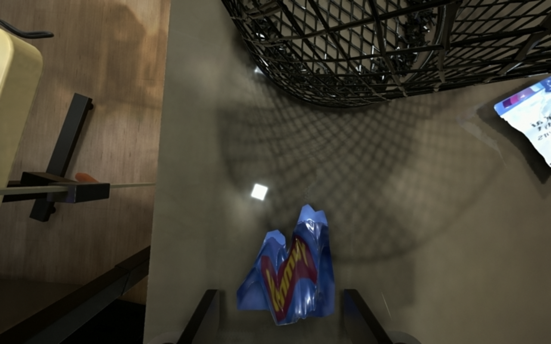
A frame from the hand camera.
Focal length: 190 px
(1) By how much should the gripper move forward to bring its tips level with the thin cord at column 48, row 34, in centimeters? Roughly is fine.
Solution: The thin cord at column 48, row 34 is 10 cm ahead.
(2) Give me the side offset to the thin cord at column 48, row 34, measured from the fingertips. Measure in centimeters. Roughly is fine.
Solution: I'd say 26 cm left.
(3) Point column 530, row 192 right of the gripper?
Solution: yep
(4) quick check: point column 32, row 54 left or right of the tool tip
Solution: Left, I think.
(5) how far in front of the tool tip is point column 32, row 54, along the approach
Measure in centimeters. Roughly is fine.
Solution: 6 cm forward.
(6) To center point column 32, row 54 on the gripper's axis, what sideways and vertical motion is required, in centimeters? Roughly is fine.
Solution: The alignment correction needed for point column 32, row 54 in the tool frame is 23 cm left and 19 cm up.
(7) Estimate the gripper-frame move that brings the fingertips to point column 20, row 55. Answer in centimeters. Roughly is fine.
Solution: The gripper should go 23 cm left, 18 cm up and 5 cm forward.
